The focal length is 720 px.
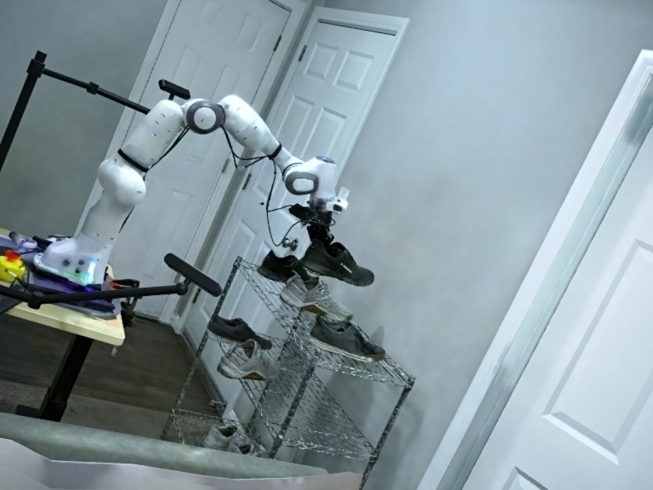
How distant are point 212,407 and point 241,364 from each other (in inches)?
48.12

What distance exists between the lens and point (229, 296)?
3963mm

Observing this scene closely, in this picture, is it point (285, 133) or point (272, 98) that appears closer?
point (285, 133)

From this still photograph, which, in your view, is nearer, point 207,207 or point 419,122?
point 419,122

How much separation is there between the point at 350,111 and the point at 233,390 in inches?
58.28

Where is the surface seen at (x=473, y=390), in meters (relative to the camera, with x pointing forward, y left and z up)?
(2.253, -0.457, -0.452)

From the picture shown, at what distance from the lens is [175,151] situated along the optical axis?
418.8 centimetres

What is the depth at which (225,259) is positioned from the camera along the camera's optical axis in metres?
4.159

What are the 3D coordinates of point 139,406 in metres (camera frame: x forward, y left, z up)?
(3.340, 0.863, -0.745)

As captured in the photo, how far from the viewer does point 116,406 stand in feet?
10.624

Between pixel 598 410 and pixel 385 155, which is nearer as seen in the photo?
pixel 598 410

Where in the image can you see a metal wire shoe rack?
[275,446]

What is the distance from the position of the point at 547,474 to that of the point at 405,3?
2.169 meters

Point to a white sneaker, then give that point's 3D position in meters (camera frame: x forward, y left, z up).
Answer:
(241, 362), at (2.542, 0.301, -0.414)

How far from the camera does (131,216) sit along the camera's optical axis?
4.210m

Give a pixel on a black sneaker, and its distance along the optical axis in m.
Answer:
[353,273], 2.586 m

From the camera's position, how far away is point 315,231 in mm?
2555

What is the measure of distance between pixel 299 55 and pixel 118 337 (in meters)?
2.473

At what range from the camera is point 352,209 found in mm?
3179

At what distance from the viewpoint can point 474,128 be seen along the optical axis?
2.651 metres
